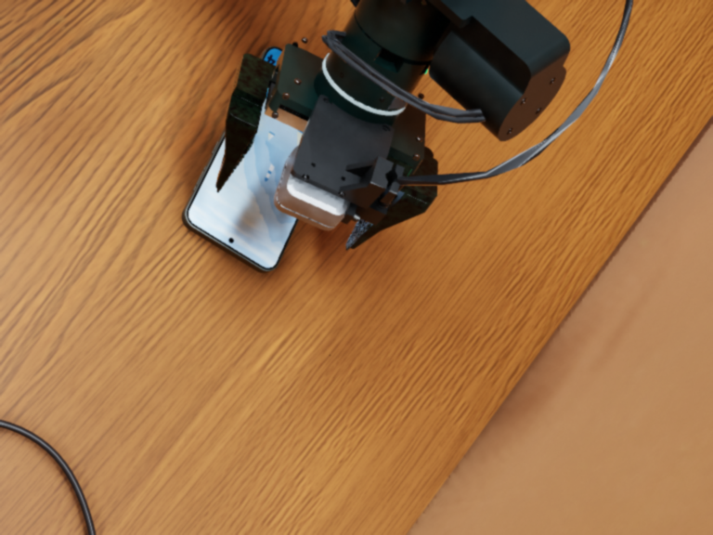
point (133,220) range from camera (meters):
1.07
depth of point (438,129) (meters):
1.20
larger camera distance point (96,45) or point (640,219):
point (640,219)
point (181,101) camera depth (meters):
1.11
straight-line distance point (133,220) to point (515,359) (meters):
0.31
